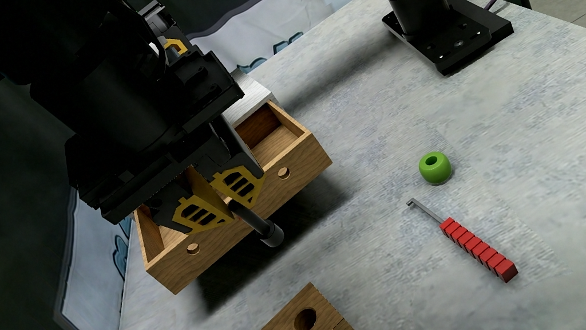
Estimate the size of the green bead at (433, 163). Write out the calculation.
Physical size ≈ 3.0 cm
Edge pixels: (428, 153), (442, 182)
Size in pixels = √((442 − 428)² + (182 − 153)²) = 32 px
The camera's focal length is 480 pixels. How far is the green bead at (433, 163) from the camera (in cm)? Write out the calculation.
Depth = focal length × physical size / size in pixels = 480 × 3.0 / 32 = 45.0 cm
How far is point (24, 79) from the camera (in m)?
0.200
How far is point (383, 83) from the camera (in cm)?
61.9
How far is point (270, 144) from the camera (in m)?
0.553
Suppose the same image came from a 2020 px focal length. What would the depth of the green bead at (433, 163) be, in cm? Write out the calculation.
Depth = focal length × physical size / size in pixels = 2020 × 3.0 / 32 = 189.4 cm
